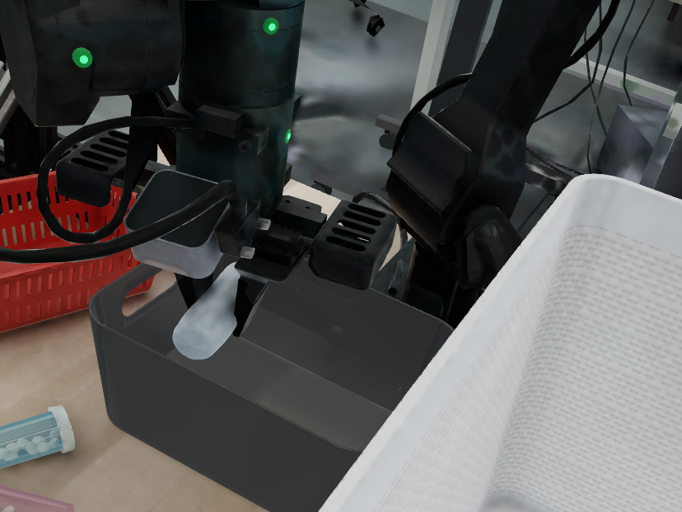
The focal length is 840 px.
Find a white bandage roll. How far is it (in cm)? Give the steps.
Position in the image: (209, 329)
Endpoints: (198, 298), (233, 330)
Size in pixels = √((233 − 198)² + (330 − 298)²) = 47 px
Physical size ≈ 2.8 cm
Distance = focal length × physical size / size in pixels = 840 × 2.8 / 47 = 50.0 cm
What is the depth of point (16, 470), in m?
0.472
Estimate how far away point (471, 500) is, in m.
0.454
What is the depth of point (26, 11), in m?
0.322
